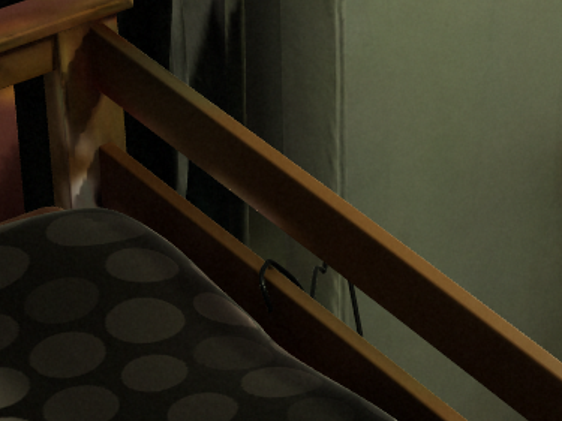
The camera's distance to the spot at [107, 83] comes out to 366 centimeters.
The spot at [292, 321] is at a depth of 347 centimeters.
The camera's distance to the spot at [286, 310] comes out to 347 centimeters.
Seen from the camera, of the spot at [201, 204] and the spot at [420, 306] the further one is the spot at [201, 204].
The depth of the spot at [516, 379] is 312 centimeters.
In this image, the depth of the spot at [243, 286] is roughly 354 centimeters.
